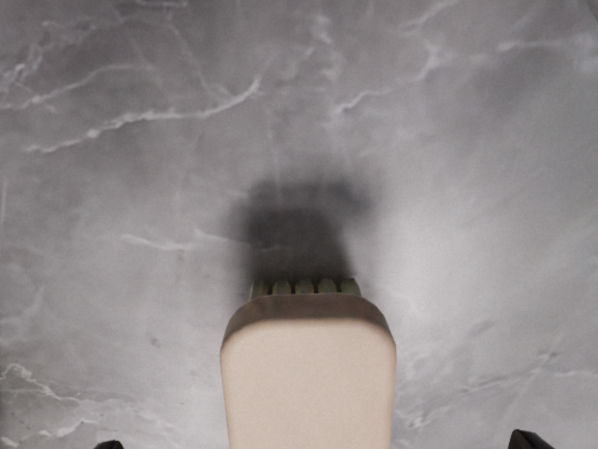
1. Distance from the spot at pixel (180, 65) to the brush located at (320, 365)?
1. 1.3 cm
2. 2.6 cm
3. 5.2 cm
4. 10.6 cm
4
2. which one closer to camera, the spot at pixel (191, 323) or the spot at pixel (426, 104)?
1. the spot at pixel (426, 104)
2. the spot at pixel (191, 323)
1
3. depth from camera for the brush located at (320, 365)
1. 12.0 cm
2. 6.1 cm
1
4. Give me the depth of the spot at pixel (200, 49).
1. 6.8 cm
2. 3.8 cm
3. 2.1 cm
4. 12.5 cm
4
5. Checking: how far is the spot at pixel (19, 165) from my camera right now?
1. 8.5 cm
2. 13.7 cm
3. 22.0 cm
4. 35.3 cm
2
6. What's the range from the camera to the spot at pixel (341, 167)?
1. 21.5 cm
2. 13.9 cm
2
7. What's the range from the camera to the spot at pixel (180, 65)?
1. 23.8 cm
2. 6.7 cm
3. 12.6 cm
3
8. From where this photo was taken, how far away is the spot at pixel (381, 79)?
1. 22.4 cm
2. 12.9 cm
2
